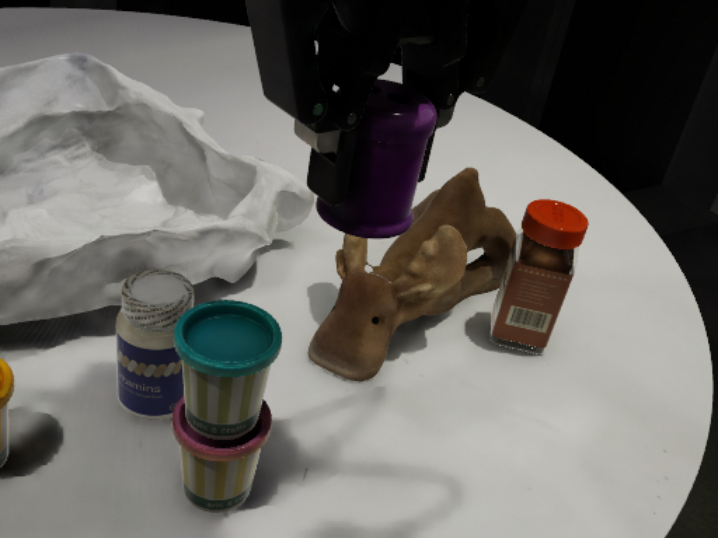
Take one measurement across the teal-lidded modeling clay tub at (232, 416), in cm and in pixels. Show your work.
Physical span ≈ 3.7 cm
Edge pixels: (185, 399), (262, 404)
Apparent span = √((262 - 185)² + (404 - 399)²) = 77 px
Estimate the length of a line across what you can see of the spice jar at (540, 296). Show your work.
Physical span ≈ 4.8 cm
Edge pixels: (500, 283), (563, 304)
Apparent span = √((563 - 500)² + (304 - 283)²) = 66 px
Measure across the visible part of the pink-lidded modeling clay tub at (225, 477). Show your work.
Physical span ≈ 3.7 cm
Edge pixels: (182, 478), (252, 481)
Apparent span = √((252 - 182)² + (481 - 478)²) = 70 px
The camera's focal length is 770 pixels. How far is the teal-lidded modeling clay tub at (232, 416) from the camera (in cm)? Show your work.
Distance from the camera = focal length · physical span / apparent span = 770 · 3.7 / 77 = 37.0 cm
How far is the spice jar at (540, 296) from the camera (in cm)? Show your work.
Distance from the camera = focal length · physical span / apparent span = 770 · 4.8 / 66 = 56.0 cm
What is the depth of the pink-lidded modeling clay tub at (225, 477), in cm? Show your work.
Distance from the camera = focal length · physical span / apparent span = 770 · 3.7 / 70 = 40.7 cm
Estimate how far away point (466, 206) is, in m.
0.578
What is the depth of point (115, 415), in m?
0.461
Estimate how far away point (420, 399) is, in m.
0.514
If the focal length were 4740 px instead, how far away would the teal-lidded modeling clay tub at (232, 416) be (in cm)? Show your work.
Distance from the camera = focal length · physical span / apparent span = 4740 · 3.7 / 77 = 227.8 cm
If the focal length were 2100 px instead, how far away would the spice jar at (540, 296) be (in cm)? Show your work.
Distance from the camera = focal length · physical span / apparent span = 2100 · 4.8 / 66 = 152.7 cm
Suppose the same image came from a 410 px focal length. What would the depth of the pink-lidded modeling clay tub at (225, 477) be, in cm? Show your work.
Distance from the camera = focal length · physical span / apparent span = 410 · 3.7 / 70 = 21.7 cm
